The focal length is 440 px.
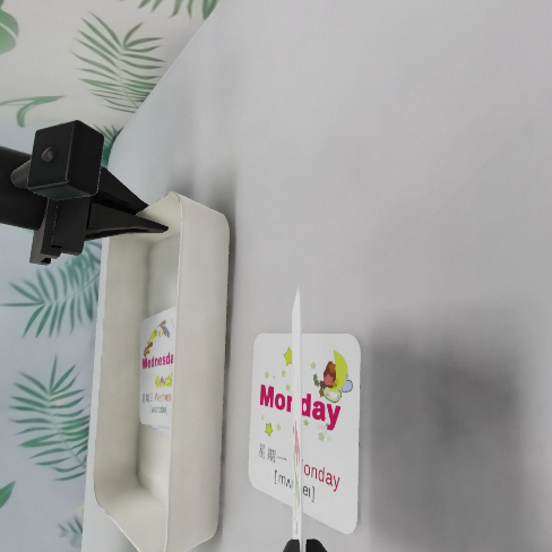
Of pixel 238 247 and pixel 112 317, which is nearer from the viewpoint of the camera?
pixel 238 247

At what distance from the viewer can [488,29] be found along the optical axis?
0.19m

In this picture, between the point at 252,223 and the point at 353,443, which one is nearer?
the point at 353,443

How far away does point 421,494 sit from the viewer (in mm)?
186

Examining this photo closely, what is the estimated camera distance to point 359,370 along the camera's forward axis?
221 millimetres

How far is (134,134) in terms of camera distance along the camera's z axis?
23.41 inches

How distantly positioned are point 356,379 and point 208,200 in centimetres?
22.8

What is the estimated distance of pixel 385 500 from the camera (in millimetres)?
201

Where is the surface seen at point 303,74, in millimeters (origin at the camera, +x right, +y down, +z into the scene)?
(18, -131, 296)

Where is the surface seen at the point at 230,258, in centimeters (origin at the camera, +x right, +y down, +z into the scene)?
(-3.6, -1.3, 34.7)

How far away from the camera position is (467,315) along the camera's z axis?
180 millimetres

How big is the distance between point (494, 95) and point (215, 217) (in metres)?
0.21

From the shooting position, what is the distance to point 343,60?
0.27m

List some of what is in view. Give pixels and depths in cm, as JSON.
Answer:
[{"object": "white storage bin", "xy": [188, 266], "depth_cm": 31.4}]

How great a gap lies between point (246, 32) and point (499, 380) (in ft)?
1.08

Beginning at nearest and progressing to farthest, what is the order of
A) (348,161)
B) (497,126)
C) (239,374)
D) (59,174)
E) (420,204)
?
(497,126)
(420,204)
(348,161)
(59,174)
(239,374)

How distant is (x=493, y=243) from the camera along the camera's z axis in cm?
17.5

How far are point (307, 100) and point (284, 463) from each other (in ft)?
0.74
